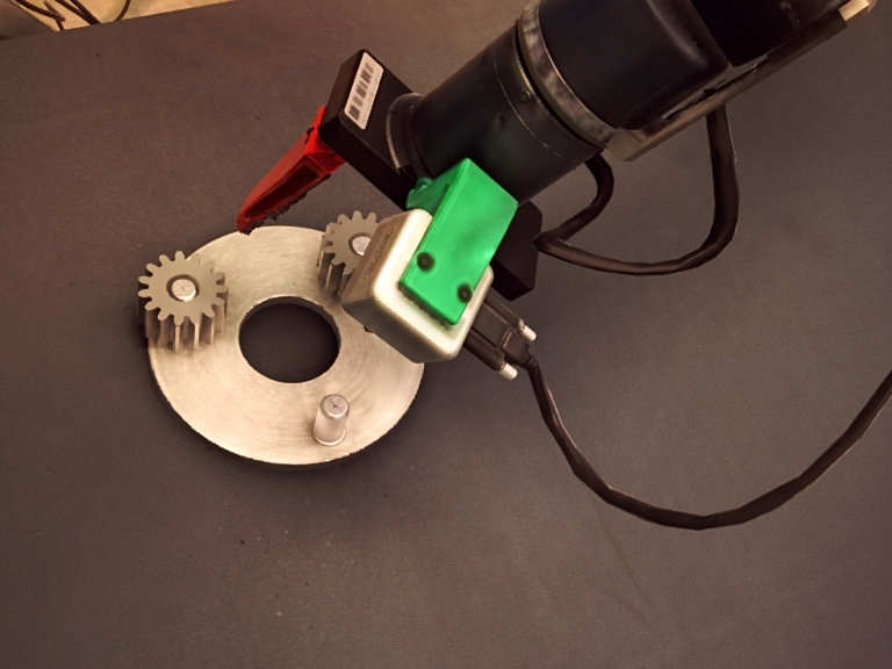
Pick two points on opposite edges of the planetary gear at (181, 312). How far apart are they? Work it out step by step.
Real size ≈ 4.5 cm
Opposite edges: (178, 352), (185, 260)
Size in pixels = √((185 − 178)² + (352 − 260)²) = 92 px
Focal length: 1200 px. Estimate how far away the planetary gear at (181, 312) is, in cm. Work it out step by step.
Depth = focal length × real size / size in pixels = 1200 × 4.5 / 92 = 58.7 cm
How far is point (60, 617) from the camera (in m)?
0.514
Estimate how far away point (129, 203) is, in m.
0.629
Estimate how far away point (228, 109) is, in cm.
67.5
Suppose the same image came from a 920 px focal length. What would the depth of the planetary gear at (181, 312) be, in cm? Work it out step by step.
Depth = focal length × real size / size in pixels = 920 × 4.5 / 92 = 45.0 cm
